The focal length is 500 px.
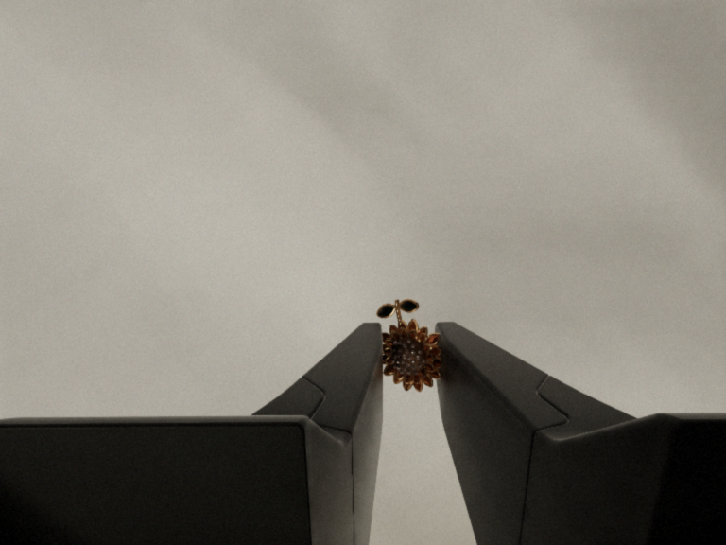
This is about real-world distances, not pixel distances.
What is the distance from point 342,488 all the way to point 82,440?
0.03m

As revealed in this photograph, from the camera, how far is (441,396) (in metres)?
0.10

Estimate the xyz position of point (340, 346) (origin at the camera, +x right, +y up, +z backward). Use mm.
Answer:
(-4, -13, -91)

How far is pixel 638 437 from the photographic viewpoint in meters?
0.04

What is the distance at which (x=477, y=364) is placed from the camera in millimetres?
81

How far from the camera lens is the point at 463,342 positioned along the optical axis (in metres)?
0.09

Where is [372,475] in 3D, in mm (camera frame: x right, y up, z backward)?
(2, -34, -85)

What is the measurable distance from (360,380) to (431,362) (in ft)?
0.10

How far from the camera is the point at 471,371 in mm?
80

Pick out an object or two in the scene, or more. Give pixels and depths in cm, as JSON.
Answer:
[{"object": "small gold jewelled brooch", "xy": [413, 346], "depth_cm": 10.2}]

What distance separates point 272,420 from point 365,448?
0.131 ft

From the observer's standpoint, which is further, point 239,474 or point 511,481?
point 511,481

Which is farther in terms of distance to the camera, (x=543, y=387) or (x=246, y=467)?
(x=543, y=387)

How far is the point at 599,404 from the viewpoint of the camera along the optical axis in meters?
0.07

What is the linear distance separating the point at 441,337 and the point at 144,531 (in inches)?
2.69

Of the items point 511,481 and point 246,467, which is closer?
point 246,467

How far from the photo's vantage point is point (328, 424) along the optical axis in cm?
6.1

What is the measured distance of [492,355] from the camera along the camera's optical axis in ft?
0.28
